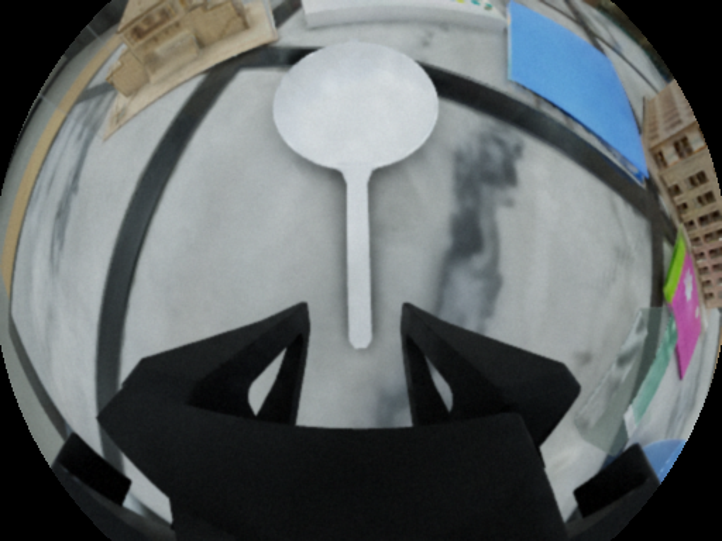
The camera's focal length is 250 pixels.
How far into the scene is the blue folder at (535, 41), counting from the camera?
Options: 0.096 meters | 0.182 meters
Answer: 0.182 meters
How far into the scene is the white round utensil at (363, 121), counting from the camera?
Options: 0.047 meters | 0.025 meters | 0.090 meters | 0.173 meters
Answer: 0.173 meters
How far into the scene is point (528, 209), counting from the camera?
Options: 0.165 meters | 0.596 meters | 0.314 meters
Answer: 0.165 meters
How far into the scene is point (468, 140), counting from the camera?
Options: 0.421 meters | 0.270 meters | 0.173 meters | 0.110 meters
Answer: 0.173 meters
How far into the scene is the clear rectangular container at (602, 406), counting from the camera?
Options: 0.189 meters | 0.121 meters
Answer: 0.121 meters
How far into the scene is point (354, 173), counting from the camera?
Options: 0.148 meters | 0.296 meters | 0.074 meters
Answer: 0.148 meters
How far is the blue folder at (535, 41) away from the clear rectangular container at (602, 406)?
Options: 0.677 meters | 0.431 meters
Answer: 0.431 meters
